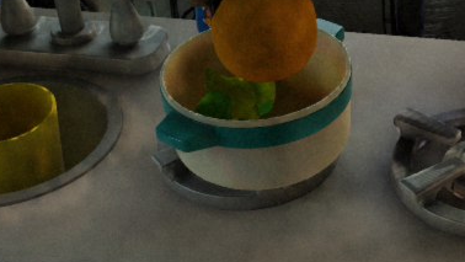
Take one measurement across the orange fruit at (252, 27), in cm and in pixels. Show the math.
Real size ≈ 6.0 cm
Edges: (211, 27), (317, 27)
Apparent size = 317 − 211 = 106 px
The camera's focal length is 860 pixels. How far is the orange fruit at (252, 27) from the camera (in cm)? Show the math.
Distance from the camera = focal length × real size ÷ apparent size = 860 × 6.0 ÷ 106 = 48.7 cm
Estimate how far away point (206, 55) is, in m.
0.599
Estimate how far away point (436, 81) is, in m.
0.690
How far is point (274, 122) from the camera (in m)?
0.507
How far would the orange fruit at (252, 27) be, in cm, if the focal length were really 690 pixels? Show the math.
Distance from the camera = focal length × real size ÷ apparent size = 690 × 6.0 ÷ 106 = 39.1 cm
